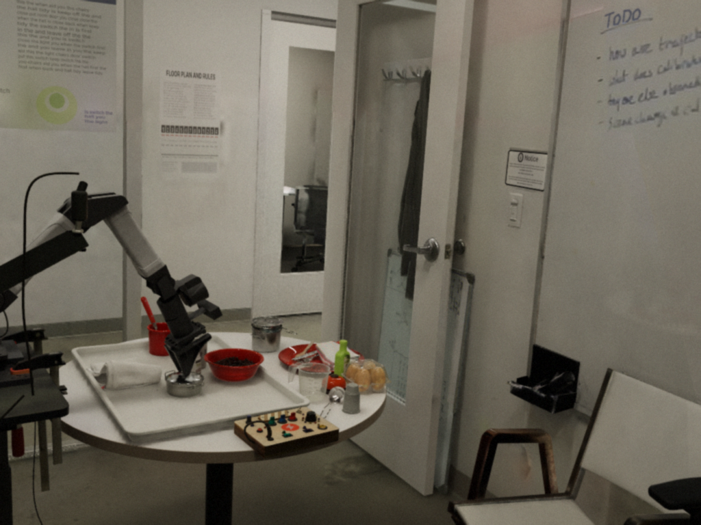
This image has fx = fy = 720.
Find the distance between the red bowl seen at x=231, y=374 and the camera.
[a] 3.3 m [b] 1.9 m [c] 1.1 m [d] 0.7 m

b

Find the distance between the clear plastic cup seen at x=313, y=380 and the camera.
[a] 1.8 m [b] 3.4 m

a

Find the distance between the spot at pixel x=68, y=450 and the camera.
[a] 3.0 m [b] 1.5 m

a

Find the distance between the small steel pot seen at x=179, y=393 and the camera.
[a] 1.2 m [b] 0.8 m [c] 1.8 m

c

Find the distance between the spot at pixel x=660, y=279 and the camera.
[a] 1.1 m [b] 2.0 m

b

